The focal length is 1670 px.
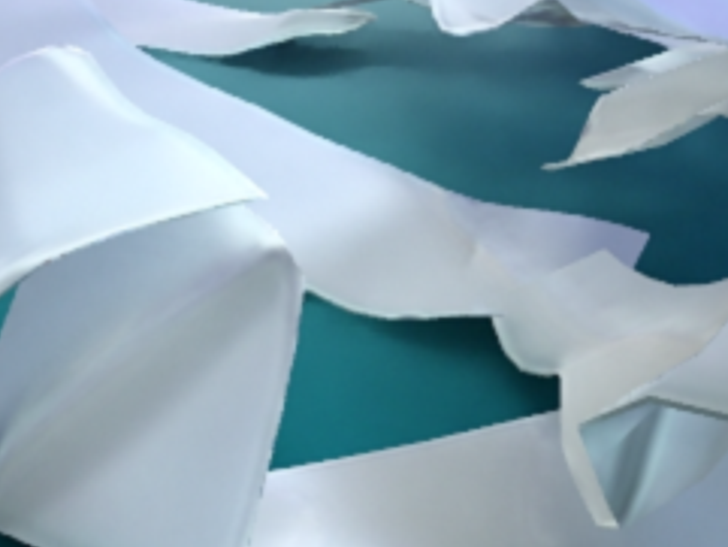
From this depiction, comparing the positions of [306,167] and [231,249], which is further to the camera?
[306,167]

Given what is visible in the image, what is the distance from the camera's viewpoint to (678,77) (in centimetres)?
26.8

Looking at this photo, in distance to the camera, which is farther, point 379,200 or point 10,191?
point 379,200

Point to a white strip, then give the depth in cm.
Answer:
(104, 194), 16.4 cm

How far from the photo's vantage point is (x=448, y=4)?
29.7cm

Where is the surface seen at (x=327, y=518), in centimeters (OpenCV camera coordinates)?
(-0.4, 2.7, 18.4)

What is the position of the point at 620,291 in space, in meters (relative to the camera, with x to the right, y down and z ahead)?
(0.035, 0.002, 0.227)

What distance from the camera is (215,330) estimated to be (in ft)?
0.530

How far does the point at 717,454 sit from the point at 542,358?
7.3cm

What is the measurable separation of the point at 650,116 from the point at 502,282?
37 millimetres

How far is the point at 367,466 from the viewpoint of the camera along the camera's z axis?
0.201 metres

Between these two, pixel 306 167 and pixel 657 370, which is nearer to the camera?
pixel 657 370

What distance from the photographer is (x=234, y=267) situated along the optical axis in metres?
0.163

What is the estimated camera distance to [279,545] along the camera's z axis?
0.175 m

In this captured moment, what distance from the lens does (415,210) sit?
284 millimetres

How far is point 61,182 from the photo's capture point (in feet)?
0.564

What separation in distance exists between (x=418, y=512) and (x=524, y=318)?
0.177ft
